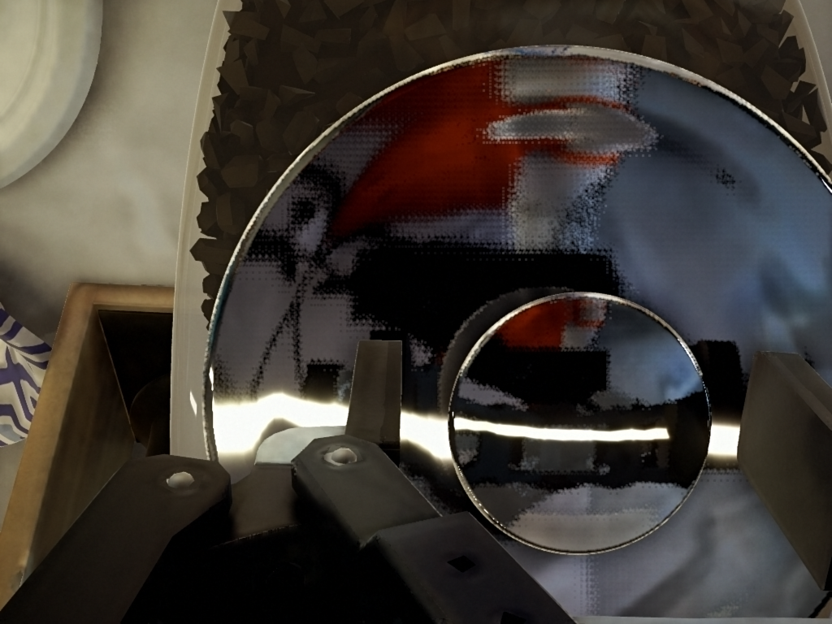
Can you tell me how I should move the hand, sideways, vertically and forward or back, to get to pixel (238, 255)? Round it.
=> The fingertips need to go 2in left, 1in up and 0in forward.
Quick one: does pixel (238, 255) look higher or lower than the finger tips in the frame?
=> In the frame, pixel (238, 255) appears higher than the finger tips.
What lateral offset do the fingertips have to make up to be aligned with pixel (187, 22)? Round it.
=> For pixel (187, 22): 4in left.
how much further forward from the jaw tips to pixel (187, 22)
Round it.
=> Roughly 6in ahead of the tips.
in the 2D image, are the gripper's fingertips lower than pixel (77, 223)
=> Yes.
